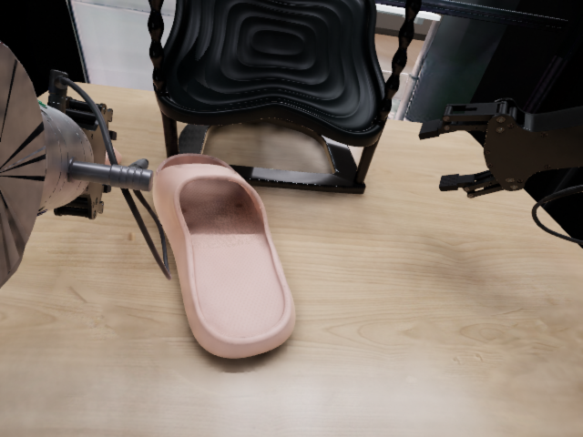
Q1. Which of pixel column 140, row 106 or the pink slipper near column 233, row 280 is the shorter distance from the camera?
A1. The pink slipper near column 233, row 280

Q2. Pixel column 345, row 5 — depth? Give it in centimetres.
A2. ~48.9 centimetres

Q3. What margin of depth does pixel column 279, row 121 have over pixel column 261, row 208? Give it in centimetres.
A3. ~25.9 centimetres

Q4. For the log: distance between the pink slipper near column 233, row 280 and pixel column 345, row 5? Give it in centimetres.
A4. ~44.3 centimetres

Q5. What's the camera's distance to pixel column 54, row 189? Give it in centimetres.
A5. ~13.6 centimetres

